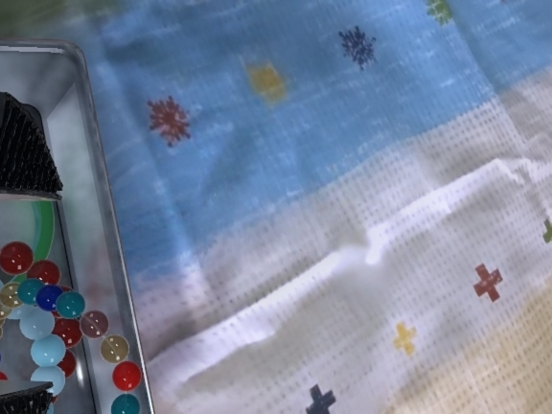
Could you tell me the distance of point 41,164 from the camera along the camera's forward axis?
17.0cm

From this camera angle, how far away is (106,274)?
0.22m

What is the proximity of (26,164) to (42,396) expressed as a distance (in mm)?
65

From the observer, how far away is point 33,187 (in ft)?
0.53

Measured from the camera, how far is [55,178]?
0.18 metres

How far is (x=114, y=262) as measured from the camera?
0.21 metres

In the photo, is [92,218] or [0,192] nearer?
[0,192]

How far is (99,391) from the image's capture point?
243mm

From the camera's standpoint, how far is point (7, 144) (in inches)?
5.88

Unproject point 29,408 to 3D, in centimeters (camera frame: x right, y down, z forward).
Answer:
(-6.5, 5.3, 16.1)

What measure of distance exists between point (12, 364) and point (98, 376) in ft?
0.11

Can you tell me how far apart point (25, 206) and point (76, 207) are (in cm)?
2.9

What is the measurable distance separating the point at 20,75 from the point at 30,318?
0.300 feet

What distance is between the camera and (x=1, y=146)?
0.15m

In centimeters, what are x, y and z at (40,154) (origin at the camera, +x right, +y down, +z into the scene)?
(-6.4, -1.4, 16.7)

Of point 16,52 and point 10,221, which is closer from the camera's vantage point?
point 16,52

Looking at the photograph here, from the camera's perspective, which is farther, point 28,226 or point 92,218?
point 28,226
